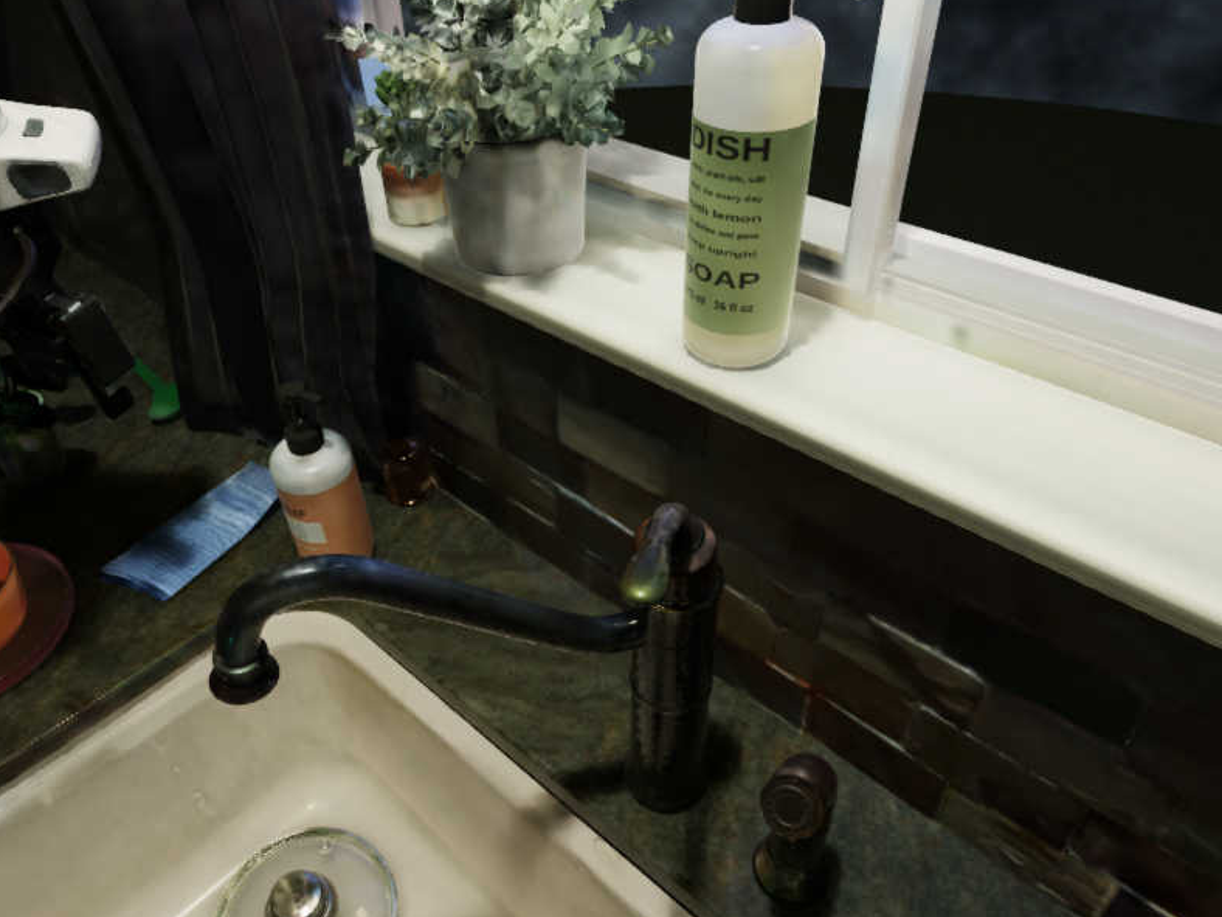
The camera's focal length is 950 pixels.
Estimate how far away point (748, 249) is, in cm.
49.0
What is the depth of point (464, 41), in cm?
51.6
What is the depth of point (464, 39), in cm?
51.6
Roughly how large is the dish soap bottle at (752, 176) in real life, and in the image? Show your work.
True size ≈ 17.6 cm
Opposite edges: (742, 365), (761, 24)
Size in the image = √((761 - 742)² + (365 - 24)²) = 342 px
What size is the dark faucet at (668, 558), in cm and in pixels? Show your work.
True size ≈ 4.8 cm
Opposite edges: (632, 547), (717, 573)
Size in the image = √((717 - 632)² + (573 - 547)²) = 89 px
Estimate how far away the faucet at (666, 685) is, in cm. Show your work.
True size ≈ 4.9 cm
Opposite edges: (629, 683), (711, 689)
Size in the image = √((711 - 629)² + (689 - 683)²) = 82 px
Distance = focal length × true size / size in the image = 950 × 4.9 / 82 = 56.8 cm
